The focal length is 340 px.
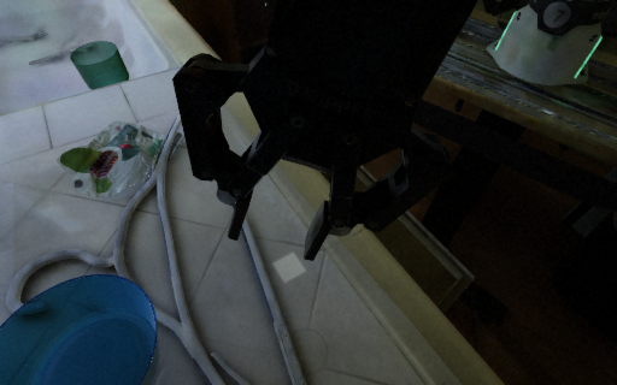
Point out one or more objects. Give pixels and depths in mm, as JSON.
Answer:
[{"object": "crumpled plastic bag", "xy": [93, 172], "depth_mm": 373}]

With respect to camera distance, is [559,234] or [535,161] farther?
[559,234]

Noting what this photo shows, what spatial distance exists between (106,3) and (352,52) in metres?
1.15

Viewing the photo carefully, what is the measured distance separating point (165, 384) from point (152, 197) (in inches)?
7.86

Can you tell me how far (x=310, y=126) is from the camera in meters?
0.16

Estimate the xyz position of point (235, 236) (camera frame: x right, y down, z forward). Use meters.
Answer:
(-0.046, 0.027, 0.214)

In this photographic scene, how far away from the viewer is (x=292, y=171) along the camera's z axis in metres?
0.42

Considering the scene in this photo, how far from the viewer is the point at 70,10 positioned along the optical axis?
1.00 meters

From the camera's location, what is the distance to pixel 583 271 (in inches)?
45.70

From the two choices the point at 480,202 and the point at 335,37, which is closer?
the point at 335,37

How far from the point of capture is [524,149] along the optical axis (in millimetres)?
697

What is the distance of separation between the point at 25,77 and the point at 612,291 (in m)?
1.80

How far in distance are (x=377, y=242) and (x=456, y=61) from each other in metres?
0.51

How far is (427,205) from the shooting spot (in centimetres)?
153.9

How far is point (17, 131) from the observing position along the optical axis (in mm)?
457

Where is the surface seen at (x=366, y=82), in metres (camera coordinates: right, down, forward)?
(0.021, -0.040, 0.124)

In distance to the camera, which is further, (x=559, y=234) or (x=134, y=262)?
(x=559, y=234)

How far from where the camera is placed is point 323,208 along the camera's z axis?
8.19 inches
